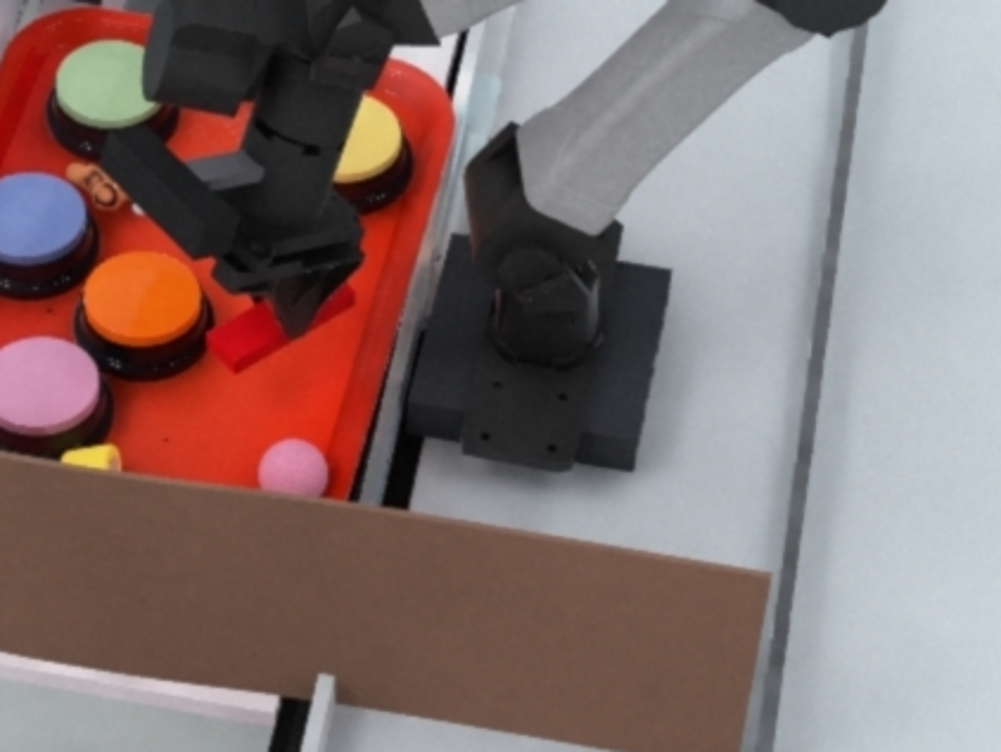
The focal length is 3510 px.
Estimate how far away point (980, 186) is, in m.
2.276
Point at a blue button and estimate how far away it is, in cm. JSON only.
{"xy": [22, 236], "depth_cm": 214.6}
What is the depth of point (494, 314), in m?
2.135
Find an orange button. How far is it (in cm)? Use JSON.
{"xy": [171, 314], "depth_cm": 211.0}
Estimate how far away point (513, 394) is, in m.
2.108
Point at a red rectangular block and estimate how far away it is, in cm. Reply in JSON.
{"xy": [240, 335], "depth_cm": 206.9}
